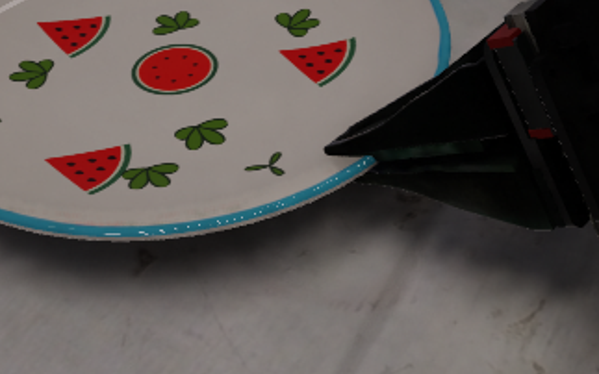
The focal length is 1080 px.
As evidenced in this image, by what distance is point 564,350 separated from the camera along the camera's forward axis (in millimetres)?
342

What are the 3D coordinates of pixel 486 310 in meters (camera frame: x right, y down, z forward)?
(0.060, 0.040, 0.352)

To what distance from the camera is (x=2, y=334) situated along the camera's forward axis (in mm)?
345

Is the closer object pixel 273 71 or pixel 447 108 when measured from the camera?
pixel 447 108

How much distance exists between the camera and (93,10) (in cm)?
44.2

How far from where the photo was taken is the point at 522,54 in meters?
0.281

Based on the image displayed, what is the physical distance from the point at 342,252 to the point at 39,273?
0.102m

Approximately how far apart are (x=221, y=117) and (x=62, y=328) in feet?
0.304

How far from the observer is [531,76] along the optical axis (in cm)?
28.3

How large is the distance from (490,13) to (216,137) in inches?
5.71

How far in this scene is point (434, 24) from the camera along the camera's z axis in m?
0.397

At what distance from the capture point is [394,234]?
0.373 meters

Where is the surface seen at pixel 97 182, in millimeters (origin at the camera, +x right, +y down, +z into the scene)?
(-67, -2, 358)

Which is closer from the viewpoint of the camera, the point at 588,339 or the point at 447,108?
the point at 447,108

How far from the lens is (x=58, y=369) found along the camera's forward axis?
1.104 ft

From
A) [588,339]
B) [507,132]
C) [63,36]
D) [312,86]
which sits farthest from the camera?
[63,36]

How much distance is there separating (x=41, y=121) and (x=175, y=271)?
7.8 cm
